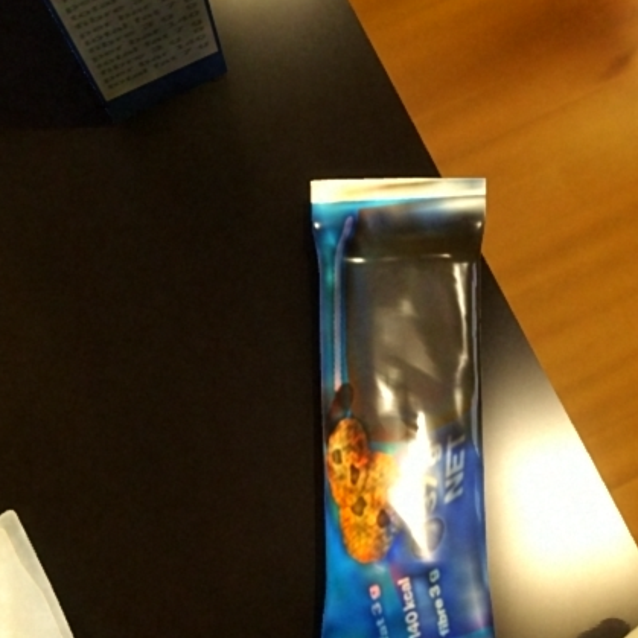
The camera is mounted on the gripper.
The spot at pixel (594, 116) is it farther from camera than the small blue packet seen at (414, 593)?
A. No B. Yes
B
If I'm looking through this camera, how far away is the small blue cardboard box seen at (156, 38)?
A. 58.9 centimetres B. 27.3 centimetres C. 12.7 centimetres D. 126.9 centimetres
B
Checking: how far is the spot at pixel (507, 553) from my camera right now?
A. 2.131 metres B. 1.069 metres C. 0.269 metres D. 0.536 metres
C
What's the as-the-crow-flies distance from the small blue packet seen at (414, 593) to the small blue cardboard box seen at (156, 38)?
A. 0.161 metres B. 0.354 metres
A
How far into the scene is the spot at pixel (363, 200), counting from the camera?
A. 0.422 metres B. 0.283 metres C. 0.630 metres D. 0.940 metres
B
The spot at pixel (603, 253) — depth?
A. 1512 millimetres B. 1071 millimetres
B
